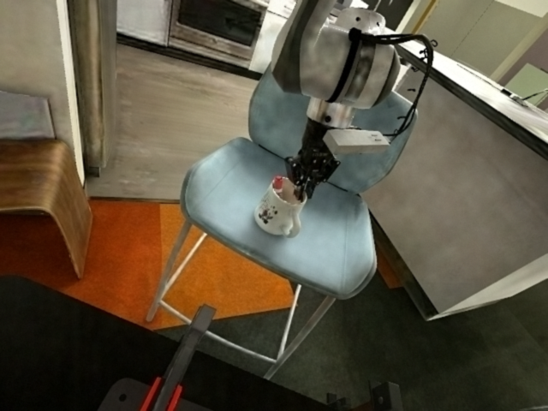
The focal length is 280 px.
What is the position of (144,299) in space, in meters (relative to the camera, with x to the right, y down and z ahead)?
(-0.480, 0.347, 1.027)

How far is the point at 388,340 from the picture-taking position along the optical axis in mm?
1306

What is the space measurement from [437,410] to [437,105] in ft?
4.653

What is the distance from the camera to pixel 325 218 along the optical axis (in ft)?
2.478

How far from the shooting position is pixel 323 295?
134.4 cm

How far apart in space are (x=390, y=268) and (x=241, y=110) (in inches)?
66.57

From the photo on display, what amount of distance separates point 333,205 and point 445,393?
1.092m

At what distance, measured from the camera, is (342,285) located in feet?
2.024

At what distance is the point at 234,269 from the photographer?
4.133 feet

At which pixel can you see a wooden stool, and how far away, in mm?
(52, 166), 811 mm

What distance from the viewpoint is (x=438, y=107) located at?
1.446 meters

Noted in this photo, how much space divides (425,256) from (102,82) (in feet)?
5.498

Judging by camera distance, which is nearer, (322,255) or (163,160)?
(322,255)

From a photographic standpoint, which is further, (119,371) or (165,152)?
(165,152)

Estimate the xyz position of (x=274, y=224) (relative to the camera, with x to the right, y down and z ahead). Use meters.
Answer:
(0.001, 0.044, 0.627)

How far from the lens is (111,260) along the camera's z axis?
108.0 centimetres

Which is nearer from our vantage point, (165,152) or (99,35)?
(99,35)

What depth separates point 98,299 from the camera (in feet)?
3.188
